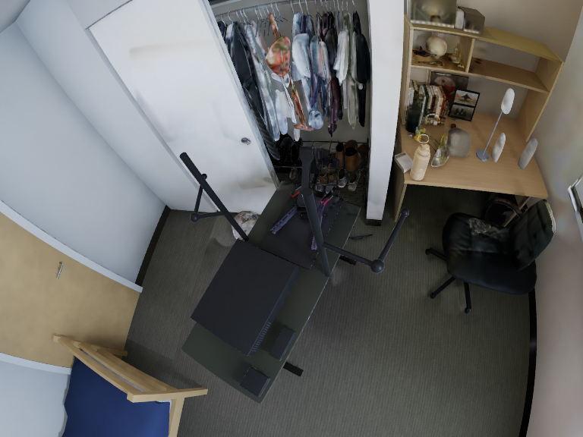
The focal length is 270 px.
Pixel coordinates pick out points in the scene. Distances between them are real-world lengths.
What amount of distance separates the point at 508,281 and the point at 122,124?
291.4cm

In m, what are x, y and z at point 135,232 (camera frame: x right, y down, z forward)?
(-1.524, 0.137, 2.294)

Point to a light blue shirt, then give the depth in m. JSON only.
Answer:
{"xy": [301, 42], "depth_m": 1.146}

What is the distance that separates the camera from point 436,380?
149.1 cm

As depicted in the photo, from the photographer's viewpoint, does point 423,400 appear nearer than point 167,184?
Yes

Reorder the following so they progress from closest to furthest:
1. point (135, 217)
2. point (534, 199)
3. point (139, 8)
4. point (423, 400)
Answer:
point (139, 8), point (423, 400), point (534, 199), point (135, 217)

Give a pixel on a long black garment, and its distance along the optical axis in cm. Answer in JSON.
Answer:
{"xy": [252, 91], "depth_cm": 136.6}

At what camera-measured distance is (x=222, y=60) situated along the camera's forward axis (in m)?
1.124

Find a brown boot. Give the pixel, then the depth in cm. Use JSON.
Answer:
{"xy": [358, 160], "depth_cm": 180.7}

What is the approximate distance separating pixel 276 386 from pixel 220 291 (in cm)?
101.8

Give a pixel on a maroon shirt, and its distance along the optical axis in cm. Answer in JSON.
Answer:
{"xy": [335, 86], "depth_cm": 139.5}

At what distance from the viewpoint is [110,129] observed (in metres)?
1.687

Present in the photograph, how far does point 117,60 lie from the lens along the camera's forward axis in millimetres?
1131

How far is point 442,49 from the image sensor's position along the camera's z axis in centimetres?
122.0

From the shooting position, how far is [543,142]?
57.05 inches

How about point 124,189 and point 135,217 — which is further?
point 135,217

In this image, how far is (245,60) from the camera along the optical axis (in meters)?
1.485

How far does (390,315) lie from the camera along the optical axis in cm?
182.6

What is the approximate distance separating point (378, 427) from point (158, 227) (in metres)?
2.752

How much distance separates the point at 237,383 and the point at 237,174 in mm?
1453

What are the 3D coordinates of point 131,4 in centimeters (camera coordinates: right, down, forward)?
(-77.1, -103.4, 82.0)
